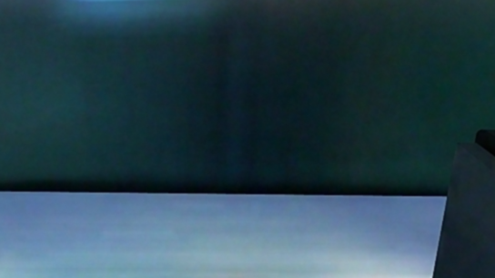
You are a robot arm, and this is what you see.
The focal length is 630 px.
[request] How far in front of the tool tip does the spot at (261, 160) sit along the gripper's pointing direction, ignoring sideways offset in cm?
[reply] 4 cm.
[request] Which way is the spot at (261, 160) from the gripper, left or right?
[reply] Right.
